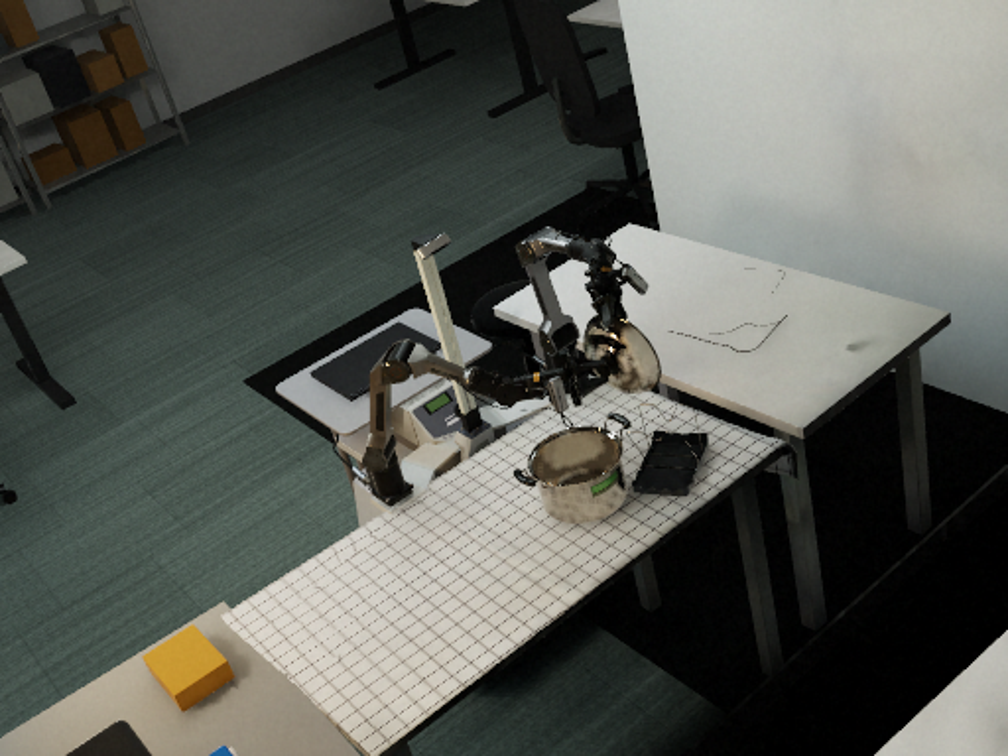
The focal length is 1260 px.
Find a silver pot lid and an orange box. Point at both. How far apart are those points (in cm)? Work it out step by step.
Silver pot lid: pixel (638, 371), depth ~ 281.4 cm
Orange box: pixel (180, 662), depth ~ 273.0 cm
Gap across the image ~ 118.9 cm
Depth gap = 281.4 - 273.0 = 8.4 cm
Distance = sqrt(gap across the image**2 + depth gap**2) = sqrt(118.9**2 + 8.4**2) = 119.2 cm
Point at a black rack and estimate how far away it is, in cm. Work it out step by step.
Pixel: (680, 465)
Edge pixels: (642, 461), (702, 465)
Apparent span = sqrt((702 - 642)**2 + (465 - 461)**2) = 60 px
Physical span ~ 15.1 cm
Distance = focal length * physical span / apparent span = 1260 * 15.1 / 60 = 317.1 cm
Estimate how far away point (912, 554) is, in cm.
352.0
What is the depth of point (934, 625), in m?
3.386
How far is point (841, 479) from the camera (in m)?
3.972
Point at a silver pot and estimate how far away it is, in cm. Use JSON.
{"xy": [562, 467], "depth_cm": 303.5}
